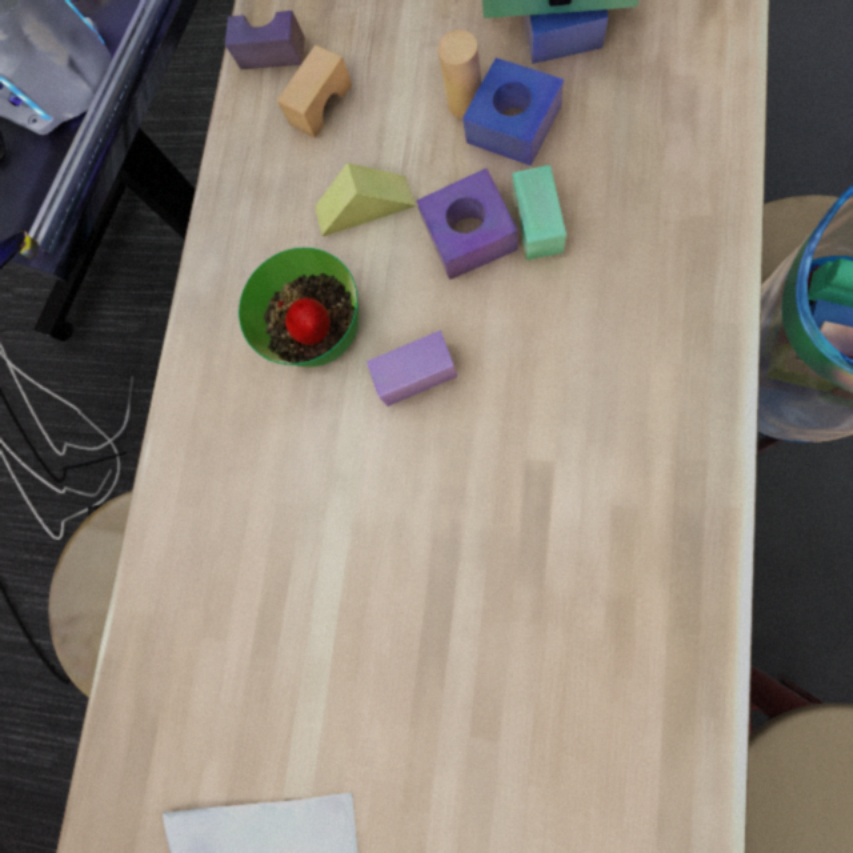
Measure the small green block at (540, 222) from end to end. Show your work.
Real size ≈ 8.3 cm
Edges: (529, 169), (548, 255)
Size in the image = sqrt((548 - 529)^2 + (255 - 169)^2) = 88 px
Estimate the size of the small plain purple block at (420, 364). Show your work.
Real size ≈ 7.5 cm
Edges: (374, 385), (448, 353)
Size in the image = sqrt((448 - 374)^2 + (385 - 353)^2) = 81 px
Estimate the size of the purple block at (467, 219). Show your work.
Real size ≈ 8.4 cm
Edges: (451, 184), (487, 263)
Size in the image = sqrt((487 - 451)^2 + (263 - 184)^2) = 87 px
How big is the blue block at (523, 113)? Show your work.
Real size ≈ 8.4 cm
Edges: (474, 96), (551, 124)
Size in the image = sqrt((551 - 474)^2 + (124 - 96)^2) = 82 px
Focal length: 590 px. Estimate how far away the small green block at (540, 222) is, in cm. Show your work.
Distance = focal length * real size / size in the image = 590 * 8.3 / 88 = 55.6 cm
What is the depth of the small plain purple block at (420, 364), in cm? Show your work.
Distance = focal length * real size / size in the image = 590 * 7.5 / 81 = 54.6 cm
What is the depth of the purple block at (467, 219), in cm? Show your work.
Distance = focal length * real size / size in the image = 590 * 8.4 / 87 = 57.0 cm
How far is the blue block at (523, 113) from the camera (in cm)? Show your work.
Distance = focal length * real size / size in the image = 590 * 8.4 / 82 = 60.4 cm
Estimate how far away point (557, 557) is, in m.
0.535
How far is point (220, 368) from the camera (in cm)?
62.3
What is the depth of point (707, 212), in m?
0.575
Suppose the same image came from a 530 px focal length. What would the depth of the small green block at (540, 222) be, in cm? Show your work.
Distance = focal length * real size / size in the image = 530 * 8.3 / 88 = 50.0 cm
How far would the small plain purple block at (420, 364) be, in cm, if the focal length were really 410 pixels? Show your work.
Distance = focal length * real size / size in the image = 410 * 7.5 / 81 = 38.0 cm
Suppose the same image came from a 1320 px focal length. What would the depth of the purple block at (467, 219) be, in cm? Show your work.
Distance = focal length * real size / size in the image = 1320 * 8.4 / 87 = 127.4 cm
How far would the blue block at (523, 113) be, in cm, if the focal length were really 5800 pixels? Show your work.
Distance = focal length * real size / size in the image = 5800 * 8.4 / 82 = 594.1 cm
